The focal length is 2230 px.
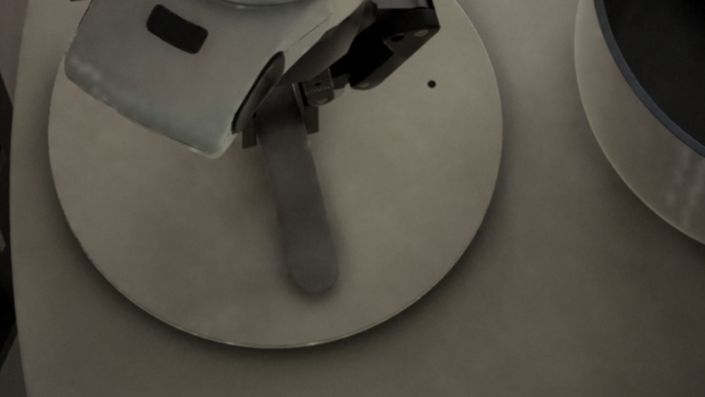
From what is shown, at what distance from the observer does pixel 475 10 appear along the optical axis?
1033mm

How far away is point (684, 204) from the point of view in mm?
927

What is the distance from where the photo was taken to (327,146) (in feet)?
3.23

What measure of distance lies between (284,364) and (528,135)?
15.3cm

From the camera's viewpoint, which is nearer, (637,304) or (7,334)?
(637,304)

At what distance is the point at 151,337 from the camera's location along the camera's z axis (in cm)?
97.7

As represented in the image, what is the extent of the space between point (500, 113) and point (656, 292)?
0.10m

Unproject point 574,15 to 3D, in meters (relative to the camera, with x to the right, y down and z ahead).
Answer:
(0.103, -0.084, 1.032)

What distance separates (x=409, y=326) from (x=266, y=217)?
3.10 inches

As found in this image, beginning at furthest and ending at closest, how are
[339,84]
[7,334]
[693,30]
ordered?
[7,334] → [693,30] → [339,84]

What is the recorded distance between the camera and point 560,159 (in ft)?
3.30

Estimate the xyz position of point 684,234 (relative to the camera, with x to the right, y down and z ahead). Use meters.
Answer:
(0.147, 0.016, 0.994)

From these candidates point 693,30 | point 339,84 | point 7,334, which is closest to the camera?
point 339,84

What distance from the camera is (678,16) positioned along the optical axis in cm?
101.4

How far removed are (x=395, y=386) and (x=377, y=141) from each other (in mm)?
108

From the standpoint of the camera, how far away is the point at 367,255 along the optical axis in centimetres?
97.0

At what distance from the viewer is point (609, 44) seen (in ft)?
2.93

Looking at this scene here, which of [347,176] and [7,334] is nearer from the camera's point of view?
[347,176]

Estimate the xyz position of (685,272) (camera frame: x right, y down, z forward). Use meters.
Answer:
(0.147, 0.032, 0.988)

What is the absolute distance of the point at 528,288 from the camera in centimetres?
98.5

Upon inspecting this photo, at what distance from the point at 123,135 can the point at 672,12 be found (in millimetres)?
254

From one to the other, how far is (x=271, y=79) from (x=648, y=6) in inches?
11.58
